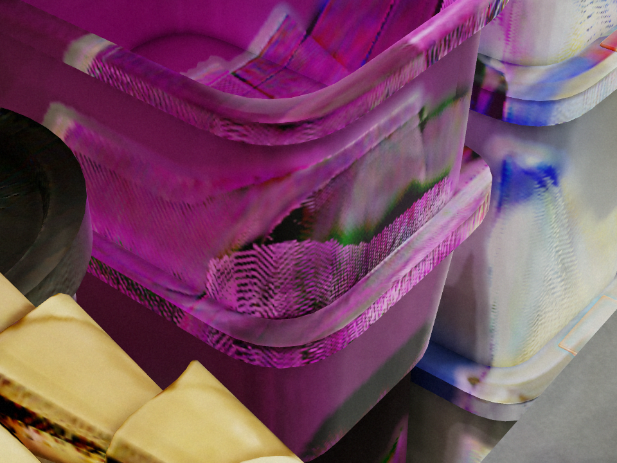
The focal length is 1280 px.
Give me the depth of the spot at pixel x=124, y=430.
48.1 cm.

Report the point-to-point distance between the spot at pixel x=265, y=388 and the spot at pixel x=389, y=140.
20.9 cm.

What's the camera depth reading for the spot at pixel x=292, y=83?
108.3 cm.

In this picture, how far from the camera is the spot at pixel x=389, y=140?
86.6 cm.

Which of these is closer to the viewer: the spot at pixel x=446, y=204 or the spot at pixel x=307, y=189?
The spot at pixel x=307, y=189.

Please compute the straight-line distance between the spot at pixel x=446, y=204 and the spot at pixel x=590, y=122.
18.3 cm.

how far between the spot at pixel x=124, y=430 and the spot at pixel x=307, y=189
36.0 cm.

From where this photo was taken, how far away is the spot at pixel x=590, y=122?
109.3 cm.

